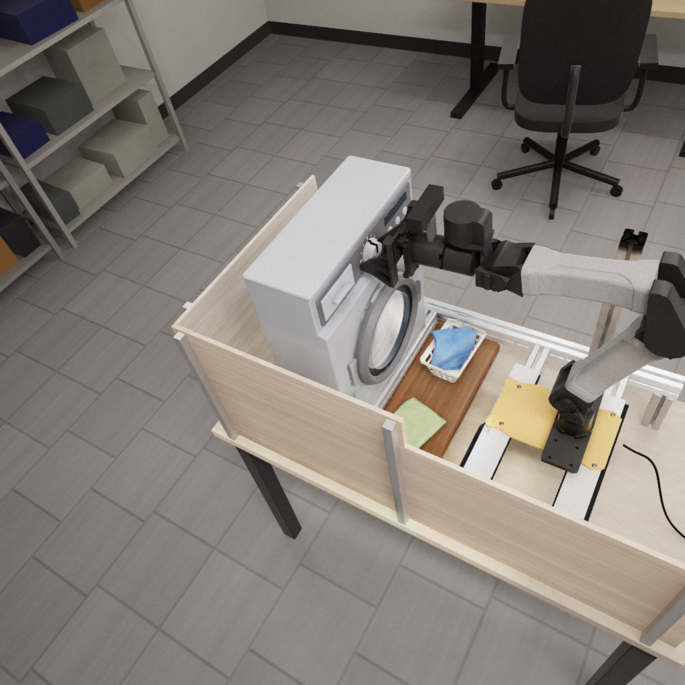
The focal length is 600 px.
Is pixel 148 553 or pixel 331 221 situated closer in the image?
pixel 331 221

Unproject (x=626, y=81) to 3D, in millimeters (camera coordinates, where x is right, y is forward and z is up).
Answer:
(1168, 2449, 1072)

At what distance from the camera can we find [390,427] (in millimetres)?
1024

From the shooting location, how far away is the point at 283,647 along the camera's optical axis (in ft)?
6.21

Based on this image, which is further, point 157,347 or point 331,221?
point 157,347

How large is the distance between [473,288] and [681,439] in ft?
4.84

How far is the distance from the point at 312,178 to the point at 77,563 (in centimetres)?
165.0

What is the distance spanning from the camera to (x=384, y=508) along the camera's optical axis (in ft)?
4.48

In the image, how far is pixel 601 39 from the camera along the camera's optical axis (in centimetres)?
232.4

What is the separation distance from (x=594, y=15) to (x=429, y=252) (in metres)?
1.86

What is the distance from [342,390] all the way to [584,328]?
1.71 m

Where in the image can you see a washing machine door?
[376,342]

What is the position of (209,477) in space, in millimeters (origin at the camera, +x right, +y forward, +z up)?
(-518, 2322, -526)

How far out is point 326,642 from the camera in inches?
74.21

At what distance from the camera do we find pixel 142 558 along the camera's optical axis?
215.0 centimetres

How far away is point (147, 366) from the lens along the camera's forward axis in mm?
2736

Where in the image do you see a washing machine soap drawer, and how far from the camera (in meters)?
(342, 286), 1.043 meters

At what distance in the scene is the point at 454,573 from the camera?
1.96 metres

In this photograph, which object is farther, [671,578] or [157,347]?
[157,347]

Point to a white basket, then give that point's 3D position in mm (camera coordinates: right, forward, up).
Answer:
(441, 372), at (228, 1377, -70)
